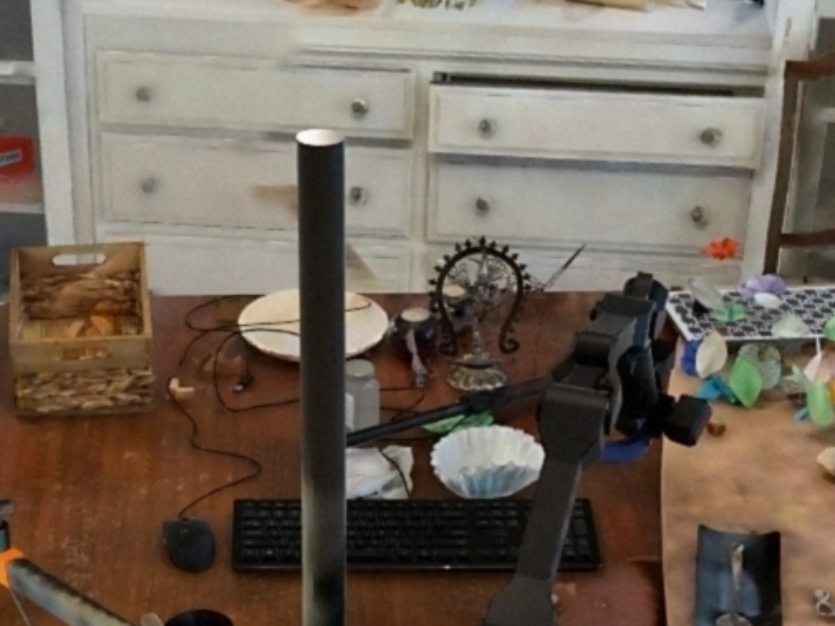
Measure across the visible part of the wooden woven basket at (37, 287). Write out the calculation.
True size ≈ 18.8 cm
Edges: (10, 333), (150, 326)
Size in pixels = √((150 - 10)² + (333 - 326)²) = 140 px
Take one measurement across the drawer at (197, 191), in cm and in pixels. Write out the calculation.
True size ≈ 19.2 cm
Edges: (196, 225), (201, 137)
Size in pixels = √((201 - 196)² + (225 - 137)²) = 88 px
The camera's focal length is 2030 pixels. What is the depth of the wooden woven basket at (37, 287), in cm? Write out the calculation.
Distance = focal length · true size / size in pixels = 2030 · 18.8 / 140 = 272.6 cm
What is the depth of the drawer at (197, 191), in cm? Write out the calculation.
Distance = focal length · true size / size in pixels = 2030 · 19.2 / 88 = 442.9 cm
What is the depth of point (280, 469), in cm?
269.5
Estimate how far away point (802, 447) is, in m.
2.78
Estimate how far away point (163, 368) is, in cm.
292.0
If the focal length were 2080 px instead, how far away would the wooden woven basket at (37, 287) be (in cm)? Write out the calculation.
Distance = focal length · true size / size in pixels = 2080 · 18.8 / 140 = 279.3 cm
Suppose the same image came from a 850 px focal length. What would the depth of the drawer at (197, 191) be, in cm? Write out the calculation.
Distance = focal length · true size / size in pixels = 850 · 19.2 / 88 = 185.5 cm
